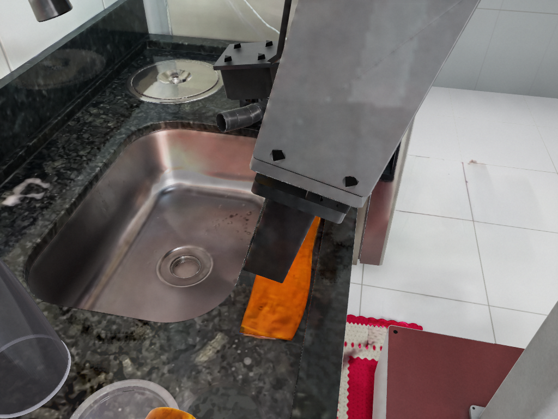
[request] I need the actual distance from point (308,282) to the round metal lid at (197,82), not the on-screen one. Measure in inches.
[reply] 25.1 in.
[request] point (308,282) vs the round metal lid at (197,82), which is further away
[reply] The round metal lid at (197,82).
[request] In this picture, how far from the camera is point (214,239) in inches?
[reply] 36.0 in.
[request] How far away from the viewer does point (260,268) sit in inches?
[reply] 9.3 in.
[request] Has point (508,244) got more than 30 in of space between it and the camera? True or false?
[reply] True.
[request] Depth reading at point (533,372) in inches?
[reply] 32.9 in.
